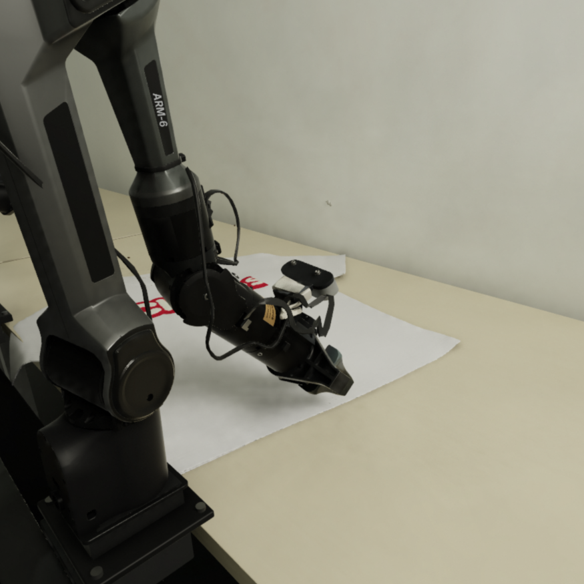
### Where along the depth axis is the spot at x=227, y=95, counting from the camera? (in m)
The depth of the spot at x=227, y=95 is 1.358 meters.

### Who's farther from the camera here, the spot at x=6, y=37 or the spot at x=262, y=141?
Of the spot at x=6, y=37 and the spot at x=262, y=141, the one sitting further away is the spot at x=262, y=141.

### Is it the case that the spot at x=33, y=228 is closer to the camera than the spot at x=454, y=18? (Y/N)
Y

